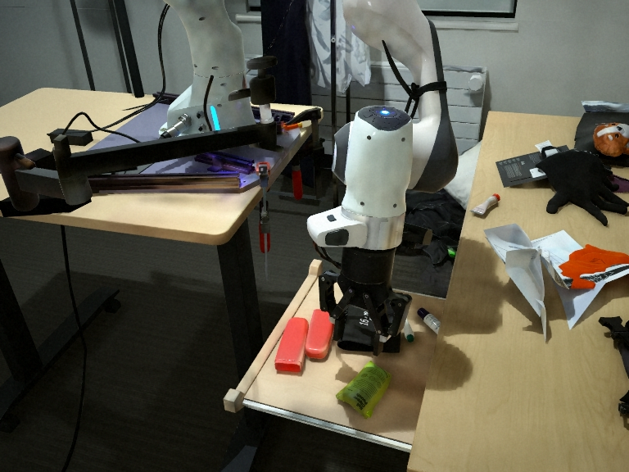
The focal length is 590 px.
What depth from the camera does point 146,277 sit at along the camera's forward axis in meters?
2.376

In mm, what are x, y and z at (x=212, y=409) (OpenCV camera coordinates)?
(-306, 520, 1780)

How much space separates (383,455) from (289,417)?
2.737 ft

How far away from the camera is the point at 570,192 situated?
121.1cm

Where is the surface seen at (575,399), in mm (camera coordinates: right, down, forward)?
(343, 215, 780)

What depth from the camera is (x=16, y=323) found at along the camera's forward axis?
172.3 cm

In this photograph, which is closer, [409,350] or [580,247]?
[409,350]

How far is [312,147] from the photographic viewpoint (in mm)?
1522

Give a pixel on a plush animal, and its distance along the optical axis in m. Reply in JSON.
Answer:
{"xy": [616, 136], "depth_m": 1.329}

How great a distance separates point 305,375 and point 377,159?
0.379 m

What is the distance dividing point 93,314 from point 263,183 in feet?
3.852

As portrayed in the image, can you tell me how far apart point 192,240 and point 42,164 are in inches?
12.70

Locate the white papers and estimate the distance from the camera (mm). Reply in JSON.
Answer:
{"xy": [518, 251], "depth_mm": 886}

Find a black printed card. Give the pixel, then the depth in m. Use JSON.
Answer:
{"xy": [507, 174], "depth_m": 1.326}

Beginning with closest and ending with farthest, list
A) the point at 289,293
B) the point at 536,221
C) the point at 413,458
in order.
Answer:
1. the point at 413,458
2. the point at 536,221
3. the point at 289,293

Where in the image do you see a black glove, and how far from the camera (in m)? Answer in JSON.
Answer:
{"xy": [577, 167], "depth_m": 1.215}

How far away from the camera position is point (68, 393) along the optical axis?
6.095 ft

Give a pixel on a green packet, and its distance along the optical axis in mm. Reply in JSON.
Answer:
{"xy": [361, 398], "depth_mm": 872}

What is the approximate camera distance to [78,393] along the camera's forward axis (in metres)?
1.856

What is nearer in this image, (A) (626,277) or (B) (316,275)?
(A) (626,277)

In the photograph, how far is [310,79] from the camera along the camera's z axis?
246.4 centimetres

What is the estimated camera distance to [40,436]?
1.720 metres
